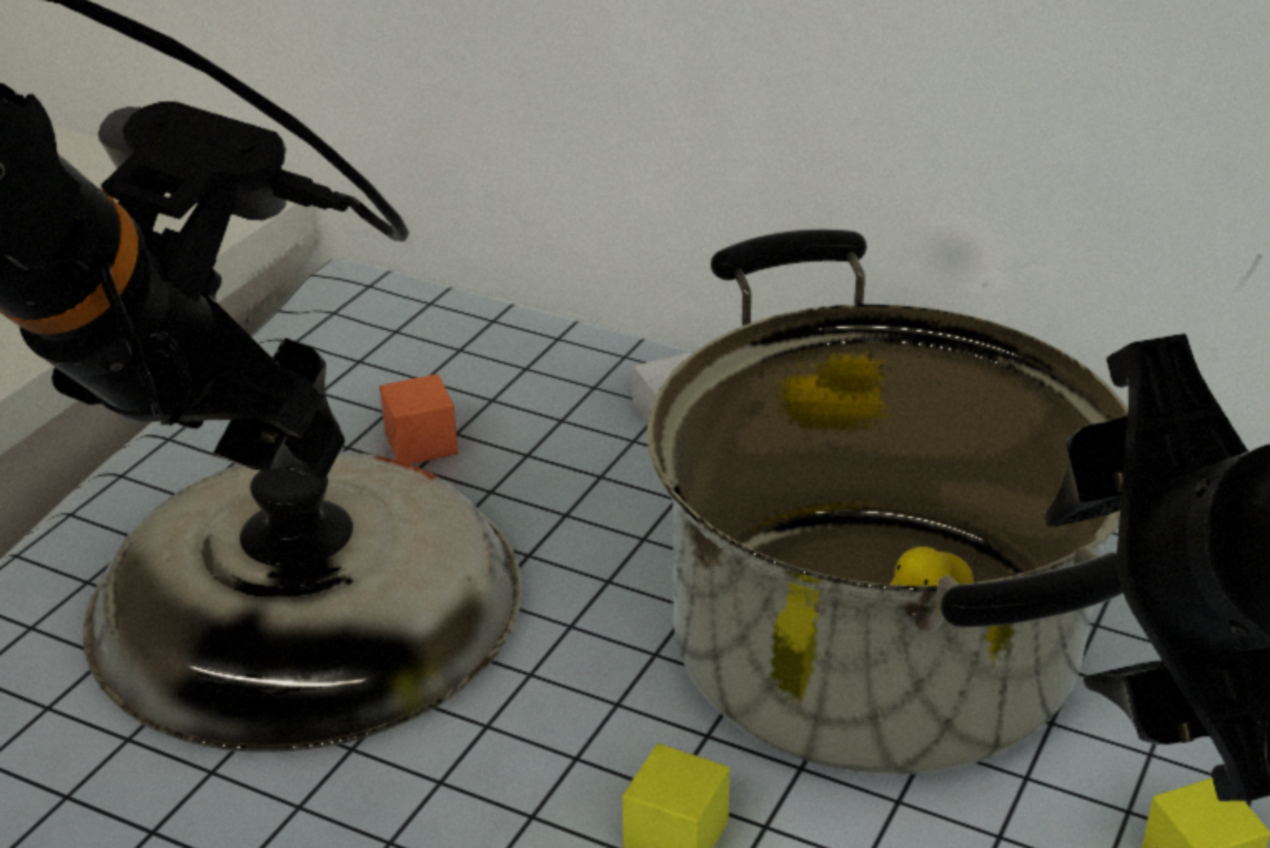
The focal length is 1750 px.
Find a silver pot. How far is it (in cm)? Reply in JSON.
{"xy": [869, 445], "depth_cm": 90.4}
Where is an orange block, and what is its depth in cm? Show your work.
Position in the image: (413, 425)
Endpoints: (411, 378), (427, 461)
Span in the image = √((427 − 411)² + (461 − 378)²) = 85 px
Physical span ≈ 4.7 cm
Distance = focal length × physical span / span in the image = 1750 × 4.7 / 85 = 96.8 cm
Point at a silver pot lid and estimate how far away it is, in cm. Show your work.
Position in the image: (265, 630)
Endpoints: (83, 632), (520, 575)
Span in the image = √((520 − 83)² + (632 − 575)²) = 441 px
Physical span ≈ 20.6 cm
Distance = focal length × physical span / span in the image = 1750 × 20.6 / 441 = 81.7 cm
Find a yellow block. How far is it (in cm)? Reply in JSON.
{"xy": [1190, 818], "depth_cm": 71.6}
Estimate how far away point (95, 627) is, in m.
0.827
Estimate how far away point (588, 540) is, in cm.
90.9
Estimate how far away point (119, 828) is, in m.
0.741
